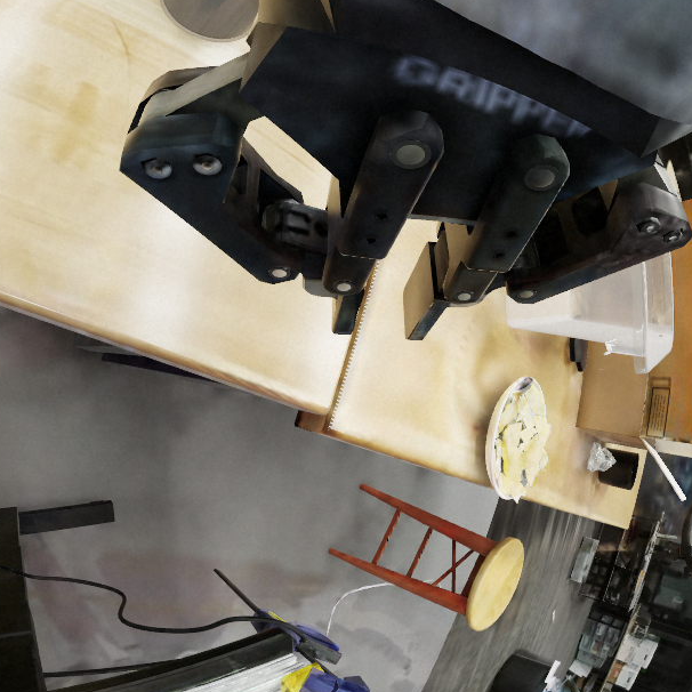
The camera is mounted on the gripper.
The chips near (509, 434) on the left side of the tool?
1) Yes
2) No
2)
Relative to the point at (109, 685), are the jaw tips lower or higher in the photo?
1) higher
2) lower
1)
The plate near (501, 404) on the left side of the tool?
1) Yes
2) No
2)
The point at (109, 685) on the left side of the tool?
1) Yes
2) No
1)
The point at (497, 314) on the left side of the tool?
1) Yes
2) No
2)
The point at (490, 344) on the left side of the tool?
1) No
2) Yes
1)
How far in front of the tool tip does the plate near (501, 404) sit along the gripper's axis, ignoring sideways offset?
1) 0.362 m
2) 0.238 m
2)
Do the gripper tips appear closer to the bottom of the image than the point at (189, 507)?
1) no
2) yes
1)
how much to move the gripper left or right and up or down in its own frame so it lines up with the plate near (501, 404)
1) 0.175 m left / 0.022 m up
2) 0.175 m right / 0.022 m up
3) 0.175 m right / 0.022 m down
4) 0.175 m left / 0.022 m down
2)
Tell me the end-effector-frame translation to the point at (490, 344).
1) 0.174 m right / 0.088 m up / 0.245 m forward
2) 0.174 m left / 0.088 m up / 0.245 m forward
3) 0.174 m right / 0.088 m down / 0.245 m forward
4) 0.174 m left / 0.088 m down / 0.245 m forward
1)
